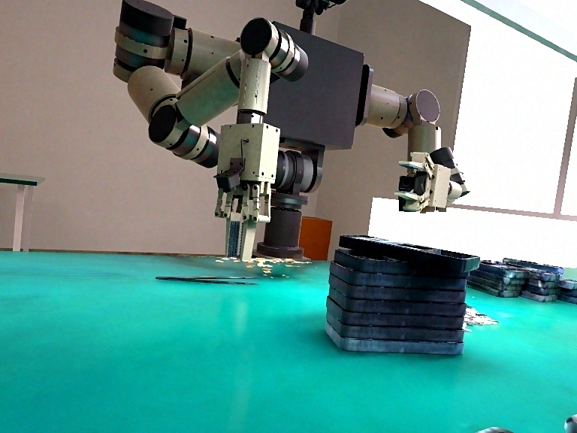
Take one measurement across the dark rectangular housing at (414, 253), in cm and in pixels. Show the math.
Real span ≈ 13.4 cm
Edges: (339, 239), (479, 266)
Span in pixels = √((479 - 339)² + (266 - 239)²) = 143 px
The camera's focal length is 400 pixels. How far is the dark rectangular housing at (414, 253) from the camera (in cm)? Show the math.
Distance = focal length · real span / span in pixels = 400 · 13.4 / 143 = 37.5 cm
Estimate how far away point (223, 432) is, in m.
0.22
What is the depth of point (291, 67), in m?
0.64
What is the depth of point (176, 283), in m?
0.53
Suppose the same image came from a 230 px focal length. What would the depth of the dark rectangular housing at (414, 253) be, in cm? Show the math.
Distance = focal length · real span / span in pixels = 230 · 13.4 / 143 = 21.6 cm
